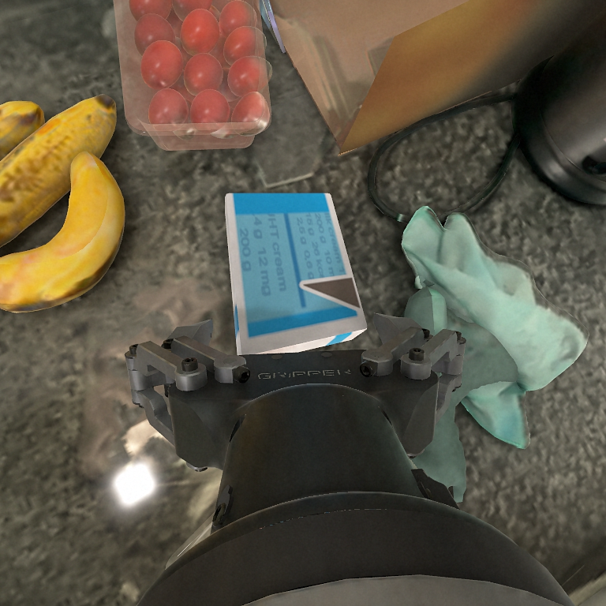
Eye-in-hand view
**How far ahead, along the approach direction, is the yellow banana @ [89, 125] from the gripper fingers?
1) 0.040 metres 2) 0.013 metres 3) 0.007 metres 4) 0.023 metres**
1

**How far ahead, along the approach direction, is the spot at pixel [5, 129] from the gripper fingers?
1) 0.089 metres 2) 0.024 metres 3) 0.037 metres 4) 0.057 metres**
3

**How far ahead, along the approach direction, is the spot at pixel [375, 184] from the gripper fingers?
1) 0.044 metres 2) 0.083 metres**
2

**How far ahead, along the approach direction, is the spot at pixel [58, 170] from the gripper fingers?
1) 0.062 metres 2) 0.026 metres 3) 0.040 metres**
2

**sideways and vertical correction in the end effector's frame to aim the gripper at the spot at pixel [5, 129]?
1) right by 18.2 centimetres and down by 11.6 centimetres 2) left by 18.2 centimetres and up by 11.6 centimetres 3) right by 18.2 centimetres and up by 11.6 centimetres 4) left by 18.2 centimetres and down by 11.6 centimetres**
2

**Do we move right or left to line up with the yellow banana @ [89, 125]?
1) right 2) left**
2

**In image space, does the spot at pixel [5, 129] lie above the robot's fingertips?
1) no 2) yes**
2

